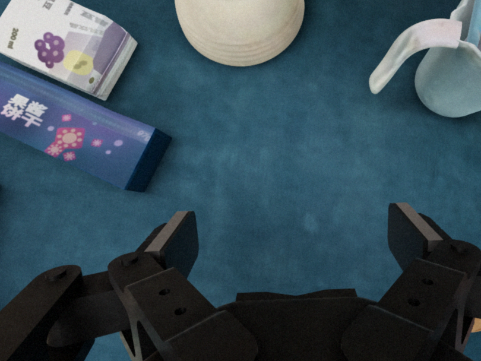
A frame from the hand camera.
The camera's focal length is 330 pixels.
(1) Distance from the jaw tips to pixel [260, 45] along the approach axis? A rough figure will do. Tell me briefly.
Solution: 15 cm from the fingertips.
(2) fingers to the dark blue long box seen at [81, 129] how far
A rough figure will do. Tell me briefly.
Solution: About 20 cm from the dark blue long box seen at [81, 129].
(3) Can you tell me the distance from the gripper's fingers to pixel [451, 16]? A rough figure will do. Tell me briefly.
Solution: Approximately 15 cm.
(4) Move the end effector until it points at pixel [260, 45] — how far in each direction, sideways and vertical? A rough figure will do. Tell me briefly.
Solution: 2 cm left and 9 cm up.
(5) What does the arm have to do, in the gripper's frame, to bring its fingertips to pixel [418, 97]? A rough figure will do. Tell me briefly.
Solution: 11 cm right, 5 cm up and 15 cm forward, relative to the hand.
